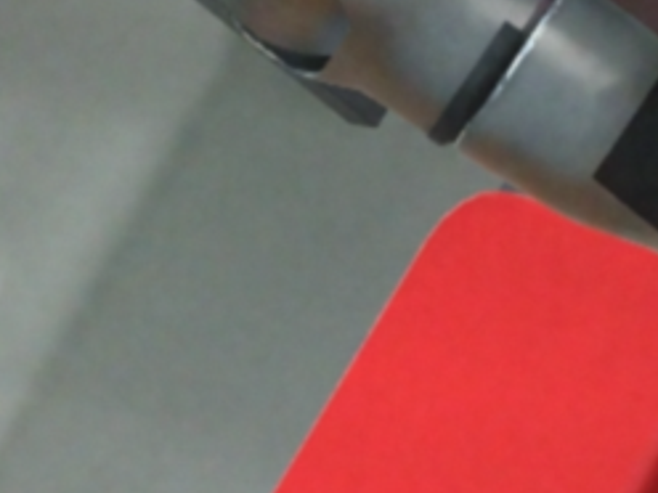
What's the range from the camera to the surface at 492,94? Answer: 110.9 cm
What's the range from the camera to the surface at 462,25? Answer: 110.4 cm
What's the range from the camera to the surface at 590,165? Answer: 111.0 cm
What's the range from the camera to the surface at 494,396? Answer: 195.6 cm
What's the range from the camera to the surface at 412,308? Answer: 204.7 cm
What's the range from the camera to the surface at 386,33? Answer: 110.6 cm
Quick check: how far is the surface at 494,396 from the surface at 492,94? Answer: 85.7 cm
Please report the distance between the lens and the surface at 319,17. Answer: 112.6 cm
